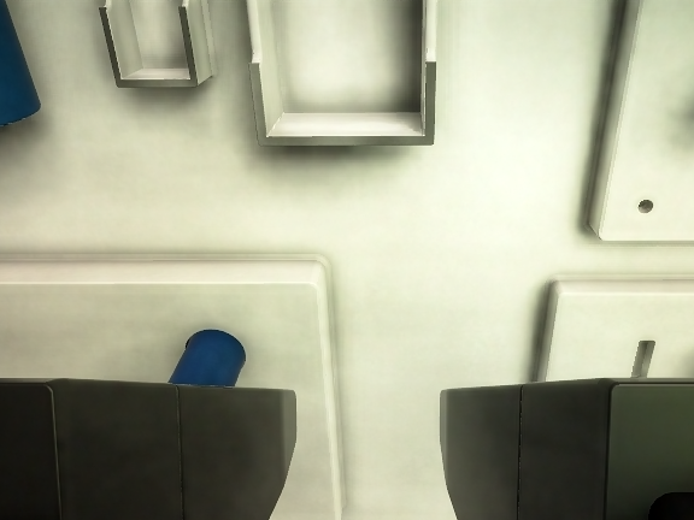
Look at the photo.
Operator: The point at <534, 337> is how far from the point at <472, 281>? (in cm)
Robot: 3 cm
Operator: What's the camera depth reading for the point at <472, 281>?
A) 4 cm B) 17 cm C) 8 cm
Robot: B) 17 cm
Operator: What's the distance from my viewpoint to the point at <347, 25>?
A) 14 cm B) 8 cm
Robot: A) 14 cm
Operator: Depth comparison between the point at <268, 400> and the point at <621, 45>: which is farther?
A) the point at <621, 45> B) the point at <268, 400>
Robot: A) the point at <621, 45>
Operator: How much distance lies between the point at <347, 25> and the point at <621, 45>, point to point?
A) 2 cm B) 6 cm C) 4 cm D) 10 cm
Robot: B) 6 cm
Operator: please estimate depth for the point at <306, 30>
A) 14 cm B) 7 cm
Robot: A) 14 cm
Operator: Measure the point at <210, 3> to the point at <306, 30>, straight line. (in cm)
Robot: 2 cm
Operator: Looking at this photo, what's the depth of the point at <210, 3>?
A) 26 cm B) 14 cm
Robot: B) 14 cm
